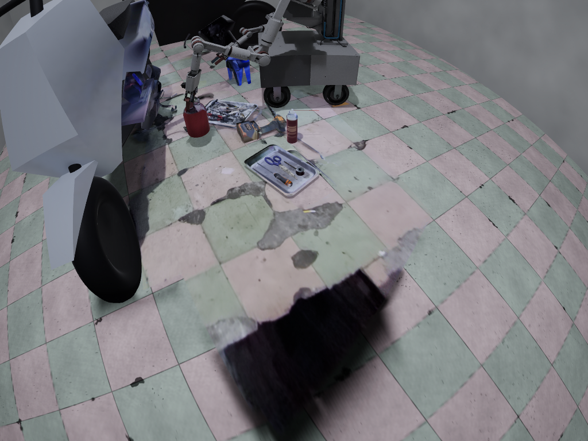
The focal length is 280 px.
the depth at the spot at pixel column 267, row 49 (feet)? Number only.
3.9
the depth at the grey metal tray at column 303, row 180 (feet)? Number only.
4.2
the depth at the blue plastic stool at column 240, row 64 (feet)? Number only.
5.7
the depth at the red spray can at column 292, row 113 (feet)? Number only.
4.3
the depth at the red metal can at column 201, row 126 (feet)? Number only.
4.3
